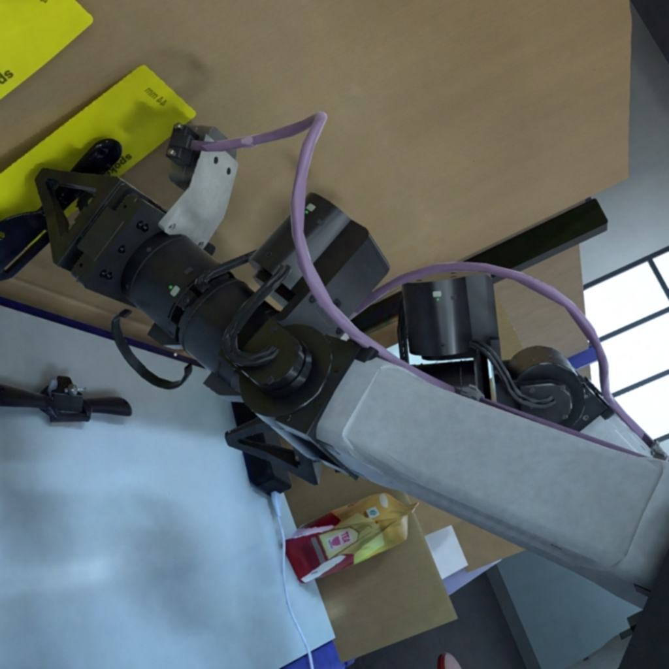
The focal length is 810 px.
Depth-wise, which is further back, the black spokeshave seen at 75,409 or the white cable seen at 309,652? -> The white cable
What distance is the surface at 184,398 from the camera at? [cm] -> 98.0 cm
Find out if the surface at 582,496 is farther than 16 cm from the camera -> Yes
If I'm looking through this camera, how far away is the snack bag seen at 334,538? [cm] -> 103.8 cm
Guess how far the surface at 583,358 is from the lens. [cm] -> 217.6 cm
